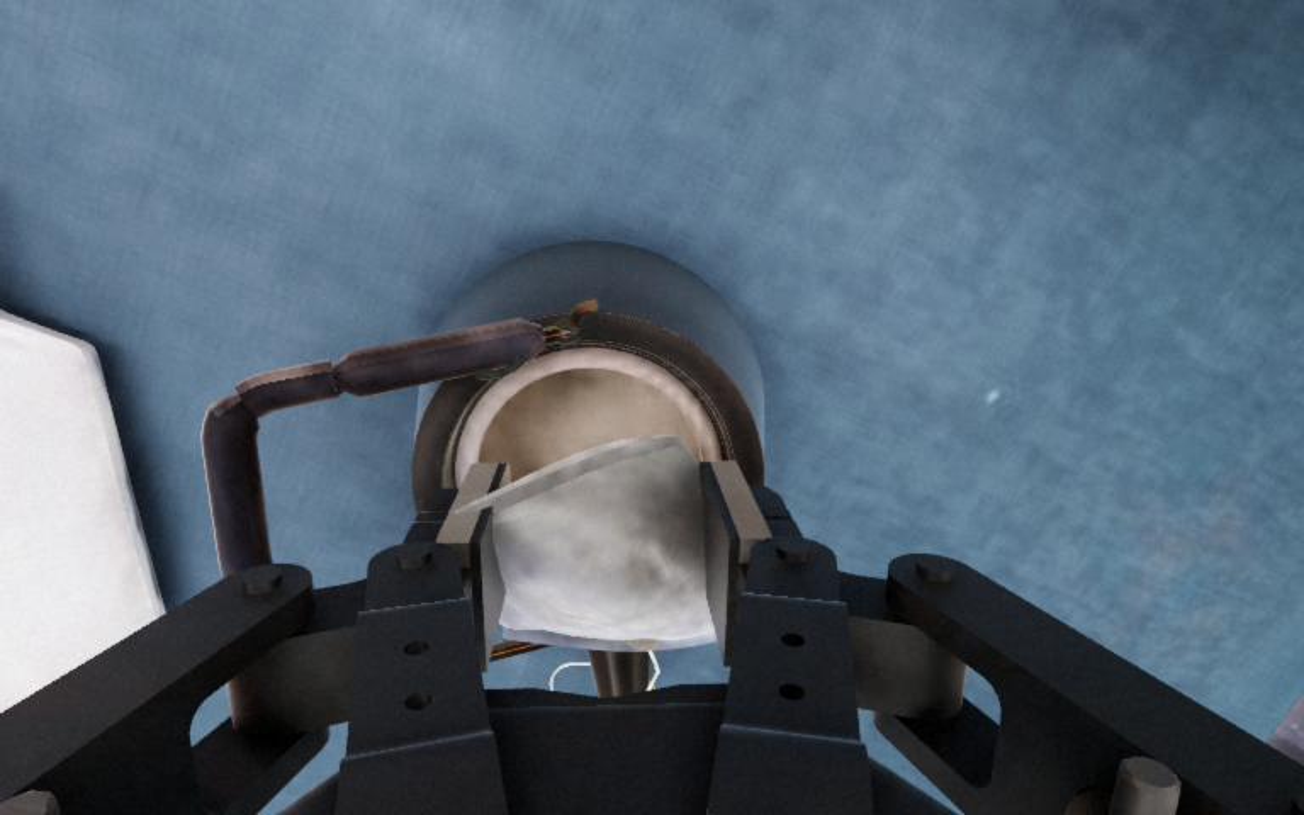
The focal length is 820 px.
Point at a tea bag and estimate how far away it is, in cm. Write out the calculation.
Pixel: (639, 535)
Edge pixels: (497, 560), (704, 538)
Span in pixels = sqrt((704 - 497)^2 + (560 - 538)^2) = 208 px
Real span: about 3.7 cm
Depth = focal length * real span / span in pixels = 820 * 3.7 / 208 = 14.6 cm
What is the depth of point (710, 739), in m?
0.080
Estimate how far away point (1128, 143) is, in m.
0.222
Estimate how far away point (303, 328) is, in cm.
22.5
